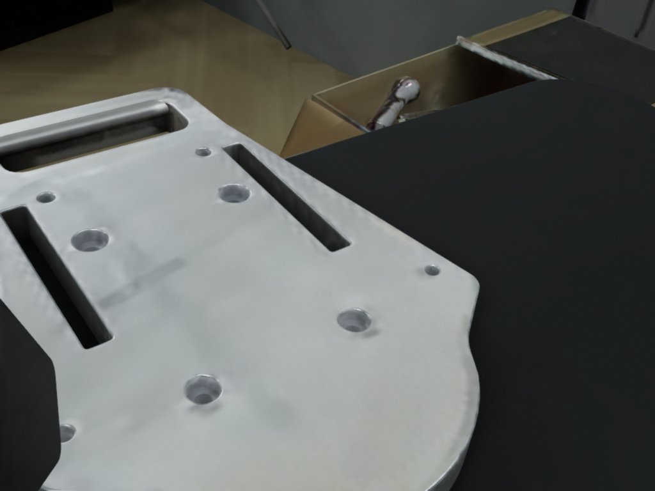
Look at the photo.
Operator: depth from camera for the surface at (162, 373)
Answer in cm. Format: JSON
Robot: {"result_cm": 28.1}
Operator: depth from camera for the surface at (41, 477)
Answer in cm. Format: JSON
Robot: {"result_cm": 8.3}
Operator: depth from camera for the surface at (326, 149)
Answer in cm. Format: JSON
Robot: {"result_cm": 44.6}
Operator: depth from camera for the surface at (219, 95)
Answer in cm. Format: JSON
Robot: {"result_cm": 199.6}
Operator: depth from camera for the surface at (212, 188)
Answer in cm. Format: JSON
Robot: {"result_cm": 37.3}
